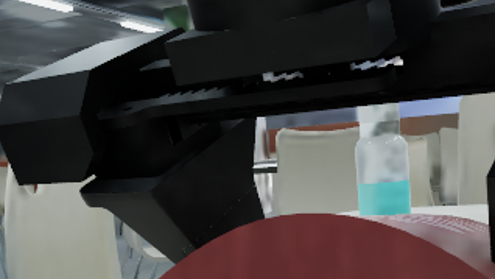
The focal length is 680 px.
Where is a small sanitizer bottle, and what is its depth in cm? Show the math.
Location: (391, 167)
Edges: (356, 170), (409, 166)
Apparent span = sqrt((409 - 356)^2 + (170 - 166)^2) = 53 px
Actual span: about 3.7 cm
Depth = focal length * actual span / apparent span = 680 * 3.7 / 53 = 47.5 cm
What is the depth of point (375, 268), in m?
0.145
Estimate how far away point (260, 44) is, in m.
0.141
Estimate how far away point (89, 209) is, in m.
1.280
